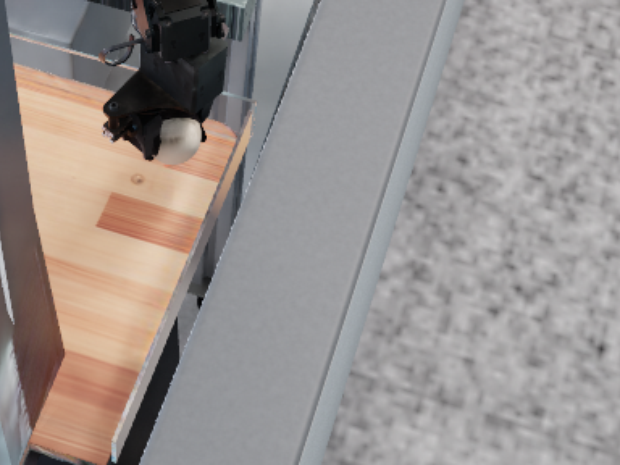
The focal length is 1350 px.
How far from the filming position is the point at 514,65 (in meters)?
1.754

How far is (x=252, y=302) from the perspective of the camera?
0.534 m

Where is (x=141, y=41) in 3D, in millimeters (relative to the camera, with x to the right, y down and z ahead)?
(-97, -110, 775)

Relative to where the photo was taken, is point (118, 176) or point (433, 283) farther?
point (433, 283)

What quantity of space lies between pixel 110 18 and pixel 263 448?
938 mm

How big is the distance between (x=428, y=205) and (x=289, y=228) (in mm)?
1075

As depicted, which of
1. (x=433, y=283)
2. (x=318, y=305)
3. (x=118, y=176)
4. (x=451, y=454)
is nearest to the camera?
(x=318, y=305)

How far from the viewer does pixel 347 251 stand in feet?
1.811

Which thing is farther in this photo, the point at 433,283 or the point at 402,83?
the point at 433,283

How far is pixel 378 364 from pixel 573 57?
53.9 cm

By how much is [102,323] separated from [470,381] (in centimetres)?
72.1

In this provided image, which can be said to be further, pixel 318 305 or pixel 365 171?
pixel 365 171

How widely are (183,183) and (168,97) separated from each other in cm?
11.0

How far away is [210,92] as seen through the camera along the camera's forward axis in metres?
0.815

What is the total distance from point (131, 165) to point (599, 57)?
39.72 inches

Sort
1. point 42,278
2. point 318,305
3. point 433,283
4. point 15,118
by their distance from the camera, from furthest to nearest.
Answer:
point 433,283 → point 42,278 → point 15,118 → point 318,305

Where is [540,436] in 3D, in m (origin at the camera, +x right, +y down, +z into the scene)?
(0.250, 0.222, 1.468)

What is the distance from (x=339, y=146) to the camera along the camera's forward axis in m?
0.581

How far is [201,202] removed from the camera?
0.911m

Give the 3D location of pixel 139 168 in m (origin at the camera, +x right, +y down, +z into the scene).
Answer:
(-0.117, -0.044, 0.921)

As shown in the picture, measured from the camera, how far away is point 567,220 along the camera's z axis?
5.343ft

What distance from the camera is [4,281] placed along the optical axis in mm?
673

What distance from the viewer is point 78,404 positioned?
0.822 metres
